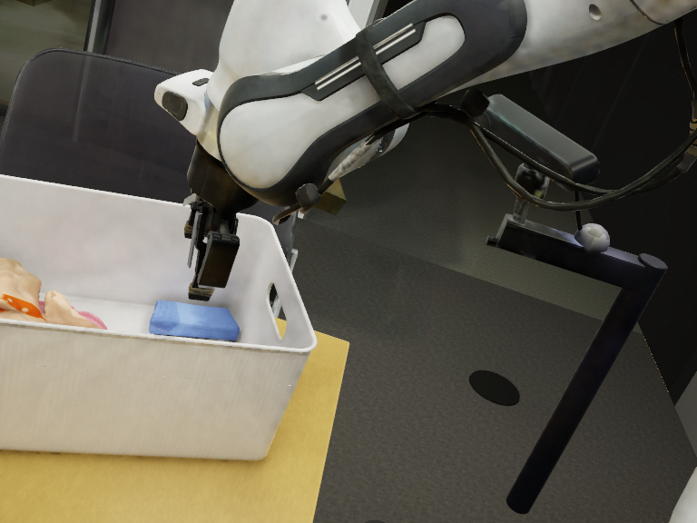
Can you tell how far the spot at pixel (462, 79) is from the camera (cm)? 51.5 cm.
Could you tell me how far apart the blue sponge at (167, 320) and the spot at pixel (112, 348) really are (cm)? 26.2 cm.
How far is the spot at pixel (22, 385) located from the spot at pixel (462, 79) (cm)? 50.0 cm.
When you look at this picture and think about how far things are from the camera, which would you say is nearer, the spot at pixel (112, 348) or the blue sponge at (167, 320)? The spot at pixel (112, 348).
Determine whether the spot at pixel (405, 422) is positioned at a distance of less than 500 cm from the camera. Reply YES or NO. YES.
